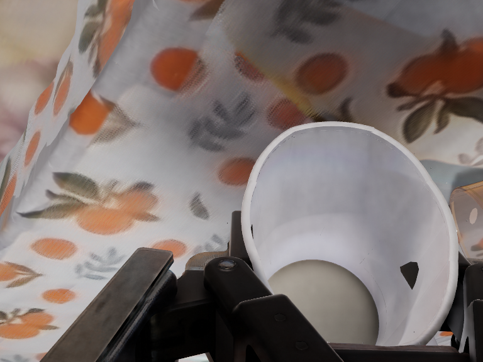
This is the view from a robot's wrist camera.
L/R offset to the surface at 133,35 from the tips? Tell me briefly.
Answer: Close to 71 mm left.
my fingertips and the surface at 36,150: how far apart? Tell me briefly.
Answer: It measures 157 mm.
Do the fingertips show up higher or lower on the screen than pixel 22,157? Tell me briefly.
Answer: In the photo, the fingertips appear lower than pixel 22,157.
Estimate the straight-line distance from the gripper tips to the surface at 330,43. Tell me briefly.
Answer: Estimated at 76 mm.
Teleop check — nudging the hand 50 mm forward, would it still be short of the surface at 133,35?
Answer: No.
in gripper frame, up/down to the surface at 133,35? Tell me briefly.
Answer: Estimate: 67 mm up.
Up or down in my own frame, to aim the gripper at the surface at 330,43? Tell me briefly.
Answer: Move up.
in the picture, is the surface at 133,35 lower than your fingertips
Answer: No.
